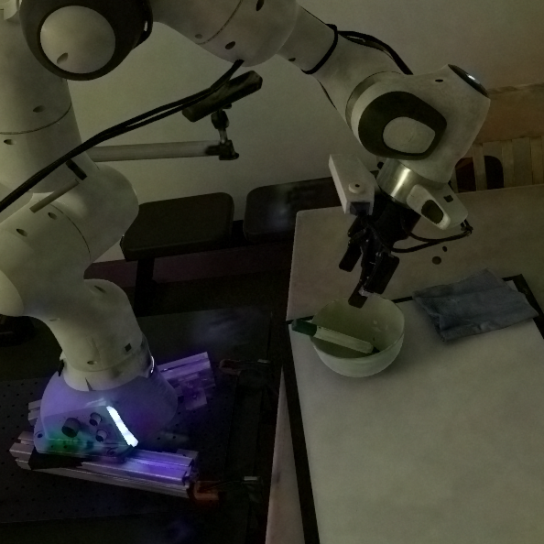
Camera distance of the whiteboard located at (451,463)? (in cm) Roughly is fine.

108

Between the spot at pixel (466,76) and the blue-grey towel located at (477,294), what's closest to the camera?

spot at pixel (466,76)

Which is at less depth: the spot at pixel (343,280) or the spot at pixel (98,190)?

spot at pixel (98,190)

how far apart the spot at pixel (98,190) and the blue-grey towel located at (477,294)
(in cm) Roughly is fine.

66

